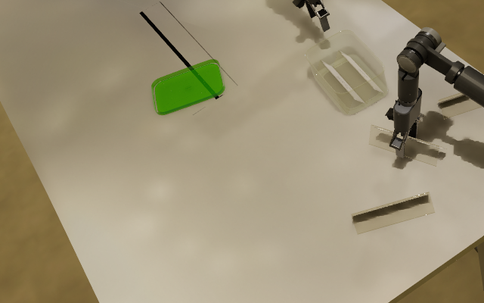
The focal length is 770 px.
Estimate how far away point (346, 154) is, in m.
2.103
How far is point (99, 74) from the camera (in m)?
2.656
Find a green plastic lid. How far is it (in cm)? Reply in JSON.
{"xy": [181, 89], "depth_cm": 247.4}
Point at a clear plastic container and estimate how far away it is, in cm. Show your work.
Location: (337, 41)
Endpoints: (321, 87), (375, 56)
Size in pixels = sqrt((375 - 321)^2 + (87 - 56)^2) = 62 px
Actual size: about 18.0 cm
Depth = focal length * actual size / size in pixels = 770 * 18.0 / 62 = 223.5 cm
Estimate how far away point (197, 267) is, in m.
2.021
